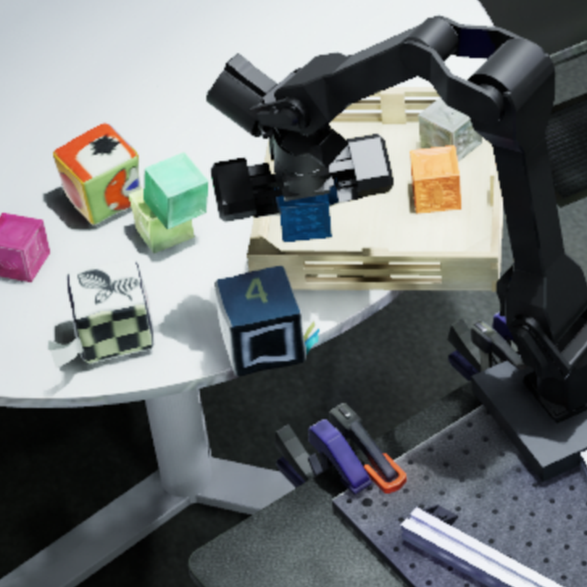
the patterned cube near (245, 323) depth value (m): 2.09
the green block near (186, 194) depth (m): 2.24
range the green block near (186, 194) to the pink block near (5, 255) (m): 0.22
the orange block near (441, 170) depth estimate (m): 2.28
